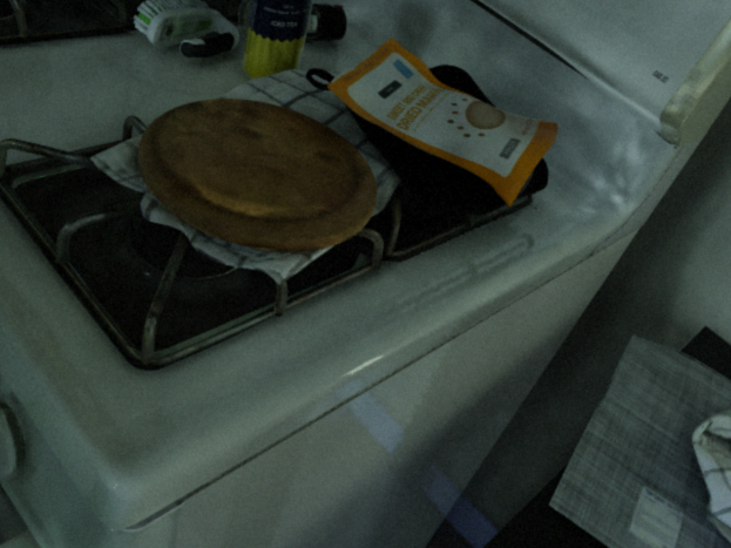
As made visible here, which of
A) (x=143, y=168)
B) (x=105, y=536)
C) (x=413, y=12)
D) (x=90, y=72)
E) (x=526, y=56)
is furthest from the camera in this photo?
(x=413, y=12)

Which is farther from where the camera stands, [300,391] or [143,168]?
[143,168]

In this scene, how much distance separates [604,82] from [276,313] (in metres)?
0.388

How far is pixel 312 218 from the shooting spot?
50.5 cm

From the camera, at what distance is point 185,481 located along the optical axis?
1.291 ft

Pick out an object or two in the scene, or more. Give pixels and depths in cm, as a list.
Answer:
- grate (41,244): 48.4 cm
- brown round board (315,203): 51.9 cm

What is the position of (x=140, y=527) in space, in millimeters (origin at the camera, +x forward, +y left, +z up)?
(388, 125, -142)

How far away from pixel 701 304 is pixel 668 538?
383 millimetres

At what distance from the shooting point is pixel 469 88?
708mm

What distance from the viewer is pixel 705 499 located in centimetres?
68.6

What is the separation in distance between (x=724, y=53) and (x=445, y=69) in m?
0.257

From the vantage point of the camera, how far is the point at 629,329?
1004mm

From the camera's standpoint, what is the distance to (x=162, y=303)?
43.2cm

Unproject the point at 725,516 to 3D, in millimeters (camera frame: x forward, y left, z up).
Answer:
(656, -354, -239)

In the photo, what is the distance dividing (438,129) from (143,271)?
27.5cm

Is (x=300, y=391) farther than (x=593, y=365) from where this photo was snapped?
No

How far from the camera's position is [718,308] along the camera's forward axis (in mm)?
898

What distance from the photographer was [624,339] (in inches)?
40.00
